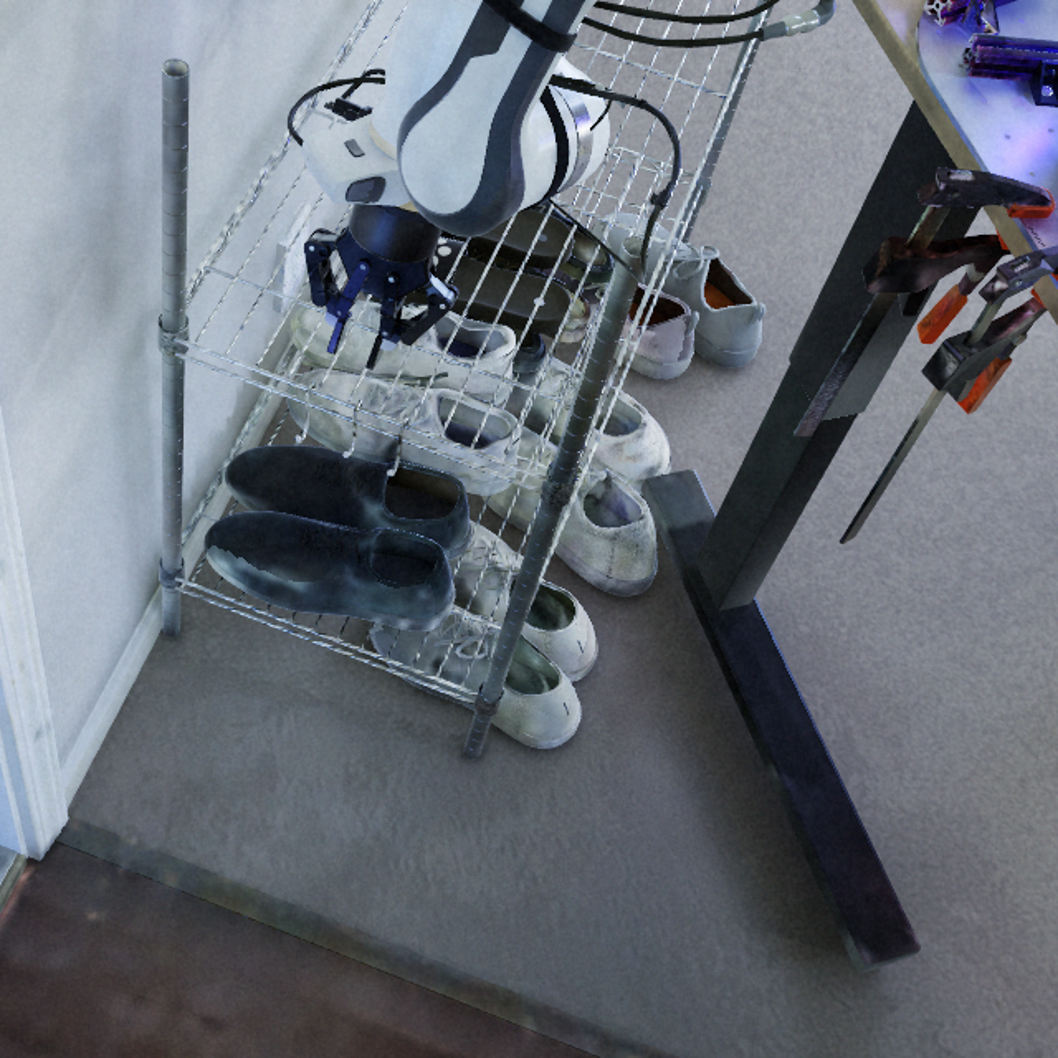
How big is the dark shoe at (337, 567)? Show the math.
Actual size ≈ 28.8 cm
Edges: (203, 545), (454, 588)
Size in pixels = √((454 − 203)² + (588 − 545)²) = 255 px
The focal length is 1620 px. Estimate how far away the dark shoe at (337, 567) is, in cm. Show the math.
Distance = focal length × actual size ÷ size in pixels = 1620 × 28.8 ÷ 255 = 183.0 cm
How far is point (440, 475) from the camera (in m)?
1.878
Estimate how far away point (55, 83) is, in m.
1.119
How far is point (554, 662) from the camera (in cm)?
198.9
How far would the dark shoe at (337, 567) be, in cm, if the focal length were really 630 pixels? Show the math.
Distance = focal length × actual size ÷ size in pixels = 630 × 28.8 ÷ 255 = 71.2 cm
